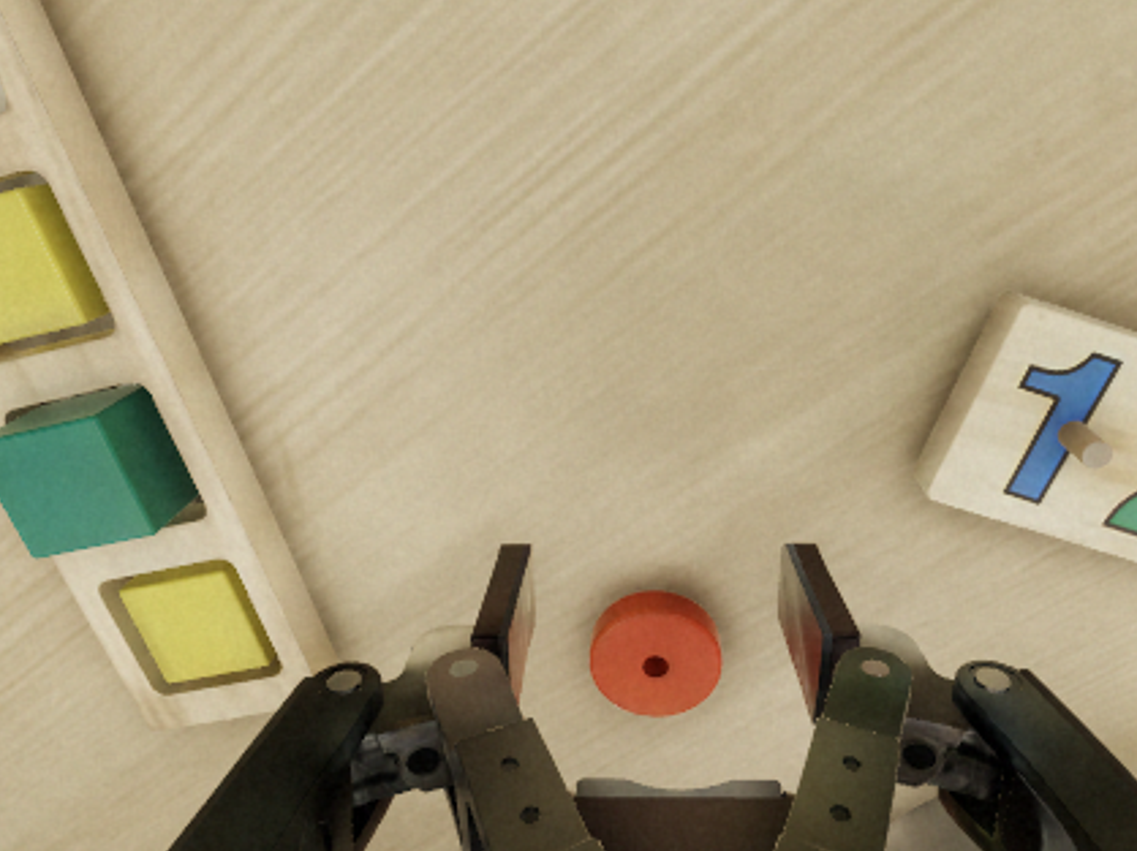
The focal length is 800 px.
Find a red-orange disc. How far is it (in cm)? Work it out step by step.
Position in the image: (675, 667)
Edges: (590, 653), (720, 653)
Size in pixels = 720 - 590 = 130 px
Real size: about 3.6 cm
Depth = focal length * real size / size in pixels = 800 * 3.6 / 130 = 22.2 cm
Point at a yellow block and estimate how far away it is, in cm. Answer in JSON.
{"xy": [25, 265], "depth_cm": 17.6}
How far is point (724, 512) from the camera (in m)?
0.215
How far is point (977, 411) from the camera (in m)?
0.188
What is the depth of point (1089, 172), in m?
0.181
